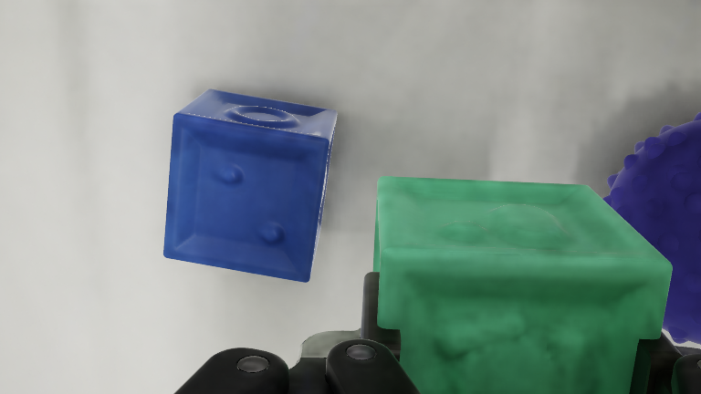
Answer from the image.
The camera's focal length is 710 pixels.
How far from pixel <377, 130> is pixel <276, 171>?
A. 1 centimetre
B. 2 centimetres
C. 6 centimetres
D. 3 centimetres
-> C. 6 centimetres
From the camera's viewpoint, is the blue block at pixel <243, 144> closer in than pixel <377, 130>?
A. Yes
B. No
-> A. Yes
Depth order question: does pixel <319, 194> come after pixel <5, 253> going away from the camera?
A. No
B. Yes
-> A. No
Give me the range from the camera to pixel <276, 171>.
A. 16 centimetres
B. 25 centimetres
C. 37 centimetres
-> B. 25 centimetres
depth from camera for pixel <120, 179>
A. 60 centimetres
B. 30 centimetres
-> B. 30 centimetres
